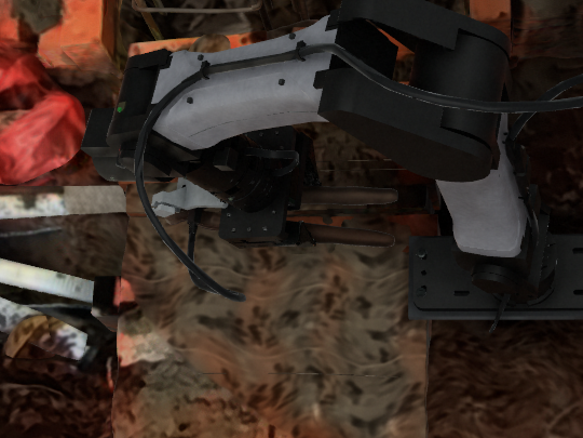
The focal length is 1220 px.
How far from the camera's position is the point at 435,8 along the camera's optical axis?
0.781 meters

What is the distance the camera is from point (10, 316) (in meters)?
1.297

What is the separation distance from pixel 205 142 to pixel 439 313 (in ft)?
1.152

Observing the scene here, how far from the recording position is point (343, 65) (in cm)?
77.4

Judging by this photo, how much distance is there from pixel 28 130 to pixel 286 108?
22.91 inches

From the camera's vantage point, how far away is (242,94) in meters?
0.826

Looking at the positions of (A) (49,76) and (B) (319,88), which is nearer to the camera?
(B) (319,88)

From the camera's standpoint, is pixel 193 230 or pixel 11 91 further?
pixel 11 91

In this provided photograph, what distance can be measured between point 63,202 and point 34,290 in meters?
0.104

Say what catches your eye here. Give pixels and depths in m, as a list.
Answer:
- mottled grey-white strip (65, 340): 1.282 m
- pliers (382, 197): 1.126 m
- straight white strip (75, 201): 1.342 m
- rusty steel rebar cage (296, 3): 1.379 m

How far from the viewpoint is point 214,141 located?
0.900 meters

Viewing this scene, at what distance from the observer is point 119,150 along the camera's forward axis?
923 millimetres

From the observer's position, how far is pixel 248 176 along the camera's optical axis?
101.1 centimetres

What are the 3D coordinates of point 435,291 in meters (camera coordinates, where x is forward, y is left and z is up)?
(1.145, -0.136, -0.068)

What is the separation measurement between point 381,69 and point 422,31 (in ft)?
0.144

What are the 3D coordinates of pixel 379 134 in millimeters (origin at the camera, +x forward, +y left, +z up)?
(769, -56, 53)

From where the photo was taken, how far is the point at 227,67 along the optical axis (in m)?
0.833

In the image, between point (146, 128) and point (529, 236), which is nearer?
point (146, 128)
